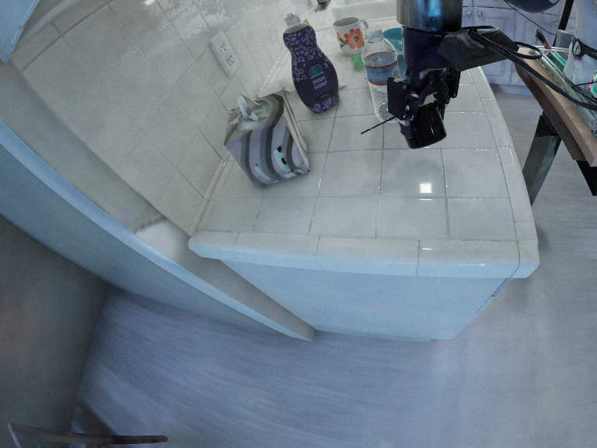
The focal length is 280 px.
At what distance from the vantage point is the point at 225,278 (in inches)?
26.34

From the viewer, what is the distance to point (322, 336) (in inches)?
49.30

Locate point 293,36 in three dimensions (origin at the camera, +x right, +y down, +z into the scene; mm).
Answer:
(-10, -366, 472)

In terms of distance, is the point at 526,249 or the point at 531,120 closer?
the point at 526,249

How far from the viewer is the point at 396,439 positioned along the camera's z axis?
2.921 ft

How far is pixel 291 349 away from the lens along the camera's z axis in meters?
1.265

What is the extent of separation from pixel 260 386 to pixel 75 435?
0.928 m

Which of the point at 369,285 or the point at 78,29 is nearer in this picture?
the point at 78,29

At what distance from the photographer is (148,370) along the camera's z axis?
144.0 cm

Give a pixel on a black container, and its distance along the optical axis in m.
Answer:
[424,130], 0.385 m

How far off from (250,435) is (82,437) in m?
0.794

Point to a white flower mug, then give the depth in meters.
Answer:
(345, 27), 0.667 meters

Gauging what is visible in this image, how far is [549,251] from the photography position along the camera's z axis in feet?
3.352

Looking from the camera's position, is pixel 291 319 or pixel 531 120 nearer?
pixel 291 319

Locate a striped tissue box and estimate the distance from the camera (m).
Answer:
(259, 155), 0.490 m

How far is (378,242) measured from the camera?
16.31 inches

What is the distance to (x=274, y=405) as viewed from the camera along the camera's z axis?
1.137 metres

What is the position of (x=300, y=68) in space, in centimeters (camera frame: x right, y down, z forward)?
(0.4, -32.5, 53.3)

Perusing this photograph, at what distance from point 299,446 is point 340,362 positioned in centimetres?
44.8

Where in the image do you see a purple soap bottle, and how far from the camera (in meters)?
(320, 98), 0.599 meters

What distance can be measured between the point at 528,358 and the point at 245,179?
1318 mm
